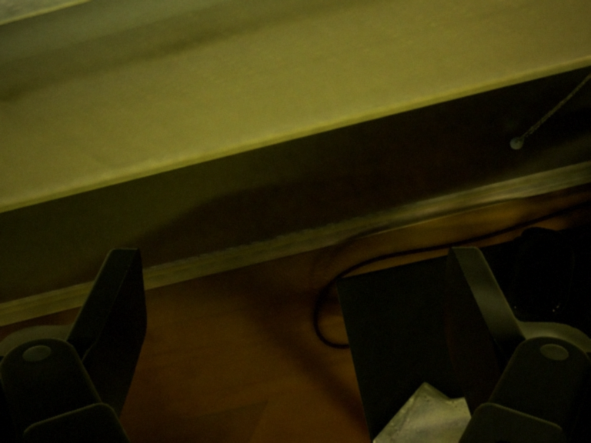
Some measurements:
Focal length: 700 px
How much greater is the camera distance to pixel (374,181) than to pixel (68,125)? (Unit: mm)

Depth difference is 437 mm.

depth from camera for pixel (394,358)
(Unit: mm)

Looks like 522 mm.

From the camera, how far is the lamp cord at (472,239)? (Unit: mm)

Roughly 1171 mm.

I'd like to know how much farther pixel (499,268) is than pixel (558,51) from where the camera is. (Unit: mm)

My estimate is 171 mm.

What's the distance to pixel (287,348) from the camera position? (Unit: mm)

Pixel (287,348) sits about 1185 mm away.

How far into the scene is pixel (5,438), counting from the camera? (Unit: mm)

Pixel (5,438) sits about 110 mm away.

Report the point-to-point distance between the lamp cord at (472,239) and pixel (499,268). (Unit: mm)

I get 664 mm.

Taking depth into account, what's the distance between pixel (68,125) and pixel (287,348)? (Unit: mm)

Close to 863 mm.

